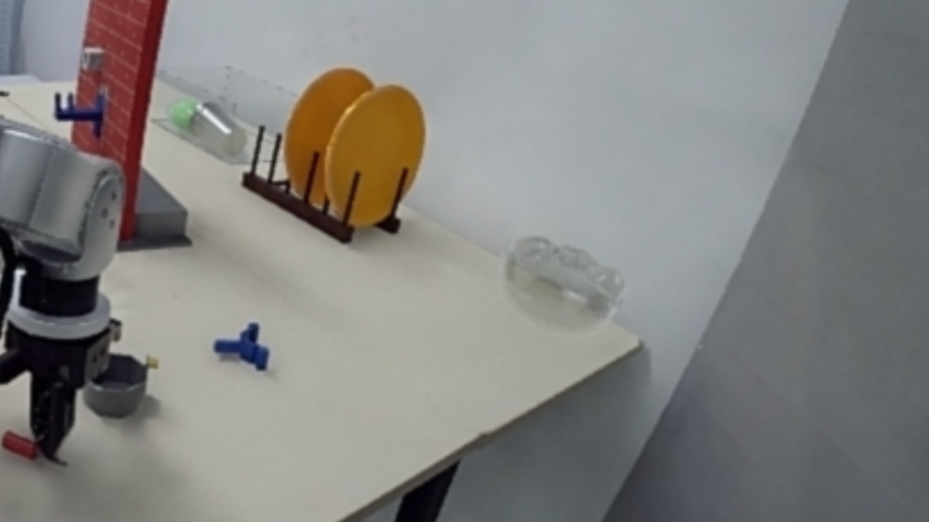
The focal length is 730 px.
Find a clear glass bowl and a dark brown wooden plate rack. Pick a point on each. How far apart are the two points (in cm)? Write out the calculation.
Clear glass bowl: at (561, 278), depth ≈ 97.4 cm
Dark brown wooden plate rack: at (314, 218), depth ≈ 95.2 cm
Offset in the image plane ≈ 34.0 cm
Depth offset = 97.4 - 95.2 = 2.2 cm
Straight-line distance = sqrt(offset in the image plane^2 + depth offset^2) = sqrt(34.0^2 + 2.2^2) = 34.1 cm
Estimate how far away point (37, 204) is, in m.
0.317
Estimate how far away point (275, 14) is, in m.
1.241
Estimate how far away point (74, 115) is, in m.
0.725
